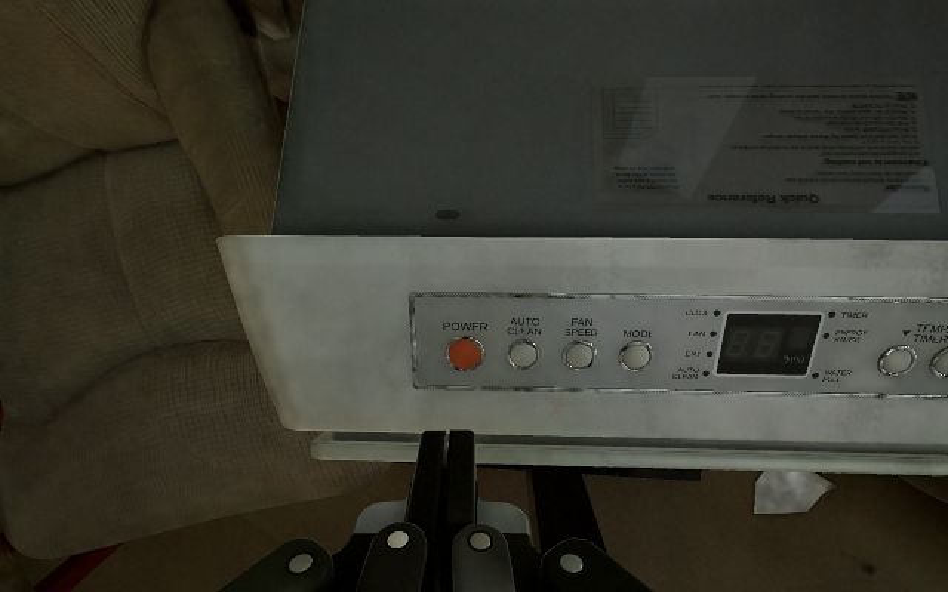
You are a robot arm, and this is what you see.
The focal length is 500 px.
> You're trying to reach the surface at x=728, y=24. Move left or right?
Should be right.
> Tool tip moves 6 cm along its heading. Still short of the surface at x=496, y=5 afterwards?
Yes.
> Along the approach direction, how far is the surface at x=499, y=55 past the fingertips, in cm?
That'd be 14.0 cm.
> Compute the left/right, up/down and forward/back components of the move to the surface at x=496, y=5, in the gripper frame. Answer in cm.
The fingertips will meet the surface at x=496, y=5 after a gripper-frame move of 1.9 cm right, 14.8 cm up and 15.3 cm forward.
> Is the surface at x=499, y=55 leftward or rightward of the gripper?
That's right.
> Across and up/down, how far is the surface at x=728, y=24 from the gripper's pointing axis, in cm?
To line the gripper up with the surface at x=728, y=24 in its own frame, it should move 12.9 cm right and 13.8 cm up.
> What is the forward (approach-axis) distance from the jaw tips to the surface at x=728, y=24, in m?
About 0.143 m, forward only.
